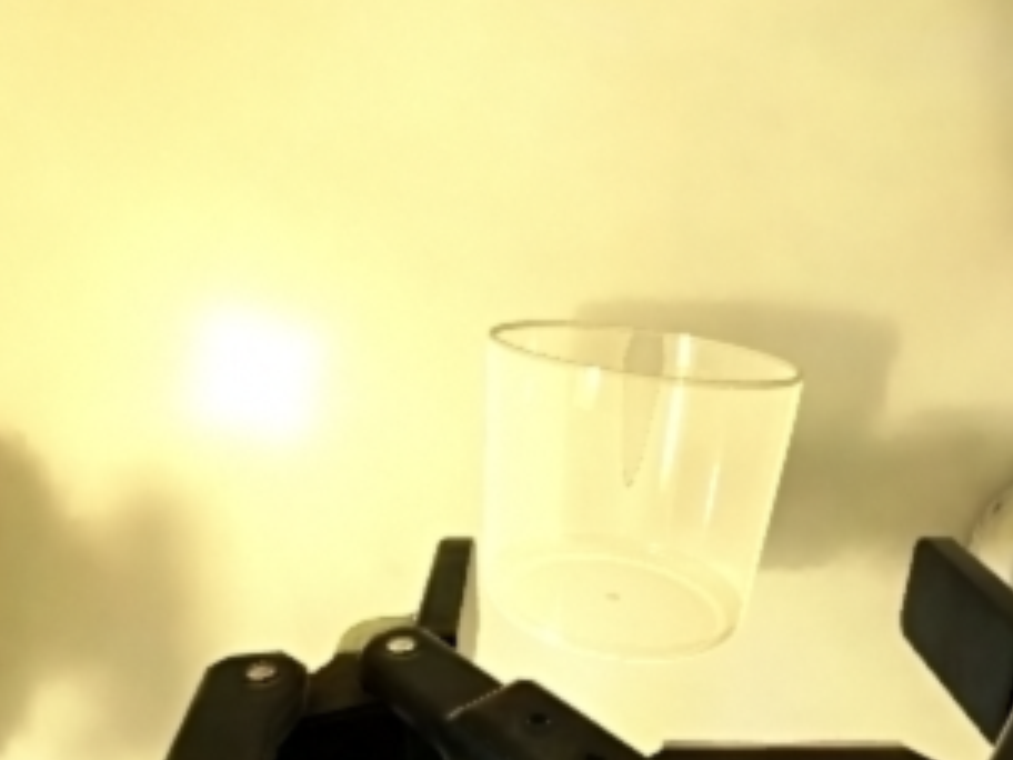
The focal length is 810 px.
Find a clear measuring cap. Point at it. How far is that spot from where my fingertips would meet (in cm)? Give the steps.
Where the fingertips would meet: at (682, 552), depth ≈ 17.2 cm
Clear measuring cap: at (634, 518), depth ≈ 15.1 cm
Ahead = object depth − fingertip depth = 15.1 − 17.2 = -2.1 cm
Right of the fingertips ≈ -1.2 cm
Down from the fingertips ≈ -0.8 cm
Straight-line distance = √(ahead² + right² + down²) = √((-2.1)² + (-1.2)² + (-0.8)²) = 2.5 cm
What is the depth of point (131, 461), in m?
0.235
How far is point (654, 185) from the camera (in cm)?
19.4
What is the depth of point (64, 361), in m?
0.229
